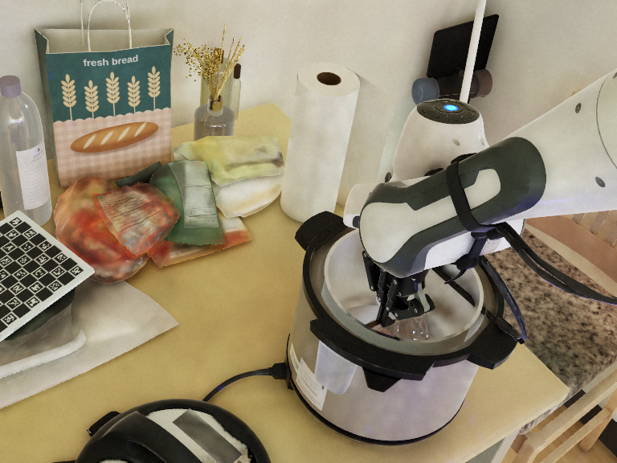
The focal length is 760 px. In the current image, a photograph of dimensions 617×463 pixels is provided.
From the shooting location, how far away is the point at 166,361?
1.138 metres

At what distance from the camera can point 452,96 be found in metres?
1.972

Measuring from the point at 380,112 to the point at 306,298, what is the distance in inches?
16.88

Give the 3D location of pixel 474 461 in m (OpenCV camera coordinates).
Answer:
(0.296, 0.411, 1.353)

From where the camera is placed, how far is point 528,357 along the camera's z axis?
1244 millimetres

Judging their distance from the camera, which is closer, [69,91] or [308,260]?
[308,260]

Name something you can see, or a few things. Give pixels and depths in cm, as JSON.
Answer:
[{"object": "white paper towel roll", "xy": [342, 130], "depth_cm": 127.7}, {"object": "reed diffuser", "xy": [210, 123], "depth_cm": 146.2}, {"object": "green packet", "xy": [194, 231], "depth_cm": 132.4}, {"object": "yellow packet", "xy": [254, 154], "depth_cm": 144.8}]

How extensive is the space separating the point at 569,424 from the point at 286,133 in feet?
2.751

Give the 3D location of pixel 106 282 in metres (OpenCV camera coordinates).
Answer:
(-0.326, 0.082, 1.223)

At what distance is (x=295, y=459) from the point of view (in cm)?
104.8

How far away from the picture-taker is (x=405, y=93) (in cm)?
197.7

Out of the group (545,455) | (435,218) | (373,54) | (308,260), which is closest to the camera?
(435,218)

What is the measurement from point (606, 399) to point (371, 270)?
1250 mm

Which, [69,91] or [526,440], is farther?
[526,440]

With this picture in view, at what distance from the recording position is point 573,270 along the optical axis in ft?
5.861

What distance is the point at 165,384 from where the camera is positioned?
1107 millimetres

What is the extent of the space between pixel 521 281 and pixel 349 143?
2.024 feet

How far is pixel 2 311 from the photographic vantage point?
1115 mm
